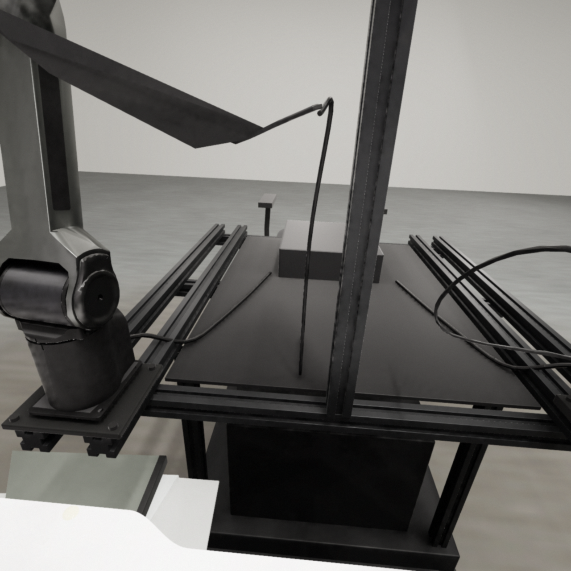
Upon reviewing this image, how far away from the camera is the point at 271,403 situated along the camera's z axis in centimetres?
44.8

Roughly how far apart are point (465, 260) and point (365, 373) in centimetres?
55.6

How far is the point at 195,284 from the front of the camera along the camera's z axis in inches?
26.77

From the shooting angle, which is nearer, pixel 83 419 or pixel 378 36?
pixel 378 36

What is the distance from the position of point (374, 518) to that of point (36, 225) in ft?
2.716

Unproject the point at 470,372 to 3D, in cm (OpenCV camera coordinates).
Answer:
(27.1, 12.7, 50.3)

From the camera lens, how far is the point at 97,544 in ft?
0.901

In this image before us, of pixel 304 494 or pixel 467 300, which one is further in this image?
pixel 304 494

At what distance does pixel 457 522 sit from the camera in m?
1.030

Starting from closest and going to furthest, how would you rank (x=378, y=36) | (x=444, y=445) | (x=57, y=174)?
(x=378, y=36)
(x=57, y=174)
(x=444, y=445)

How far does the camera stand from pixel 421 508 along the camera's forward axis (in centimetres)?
81.2

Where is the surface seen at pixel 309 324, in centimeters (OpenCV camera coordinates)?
(4.3, 7.0, 60.6)

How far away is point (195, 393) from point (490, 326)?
0.492m

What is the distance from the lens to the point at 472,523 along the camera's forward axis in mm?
1029

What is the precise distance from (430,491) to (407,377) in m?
0.558

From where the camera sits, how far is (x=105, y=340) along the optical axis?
0.356 meters

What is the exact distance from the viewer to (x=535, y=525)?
1.032 meters
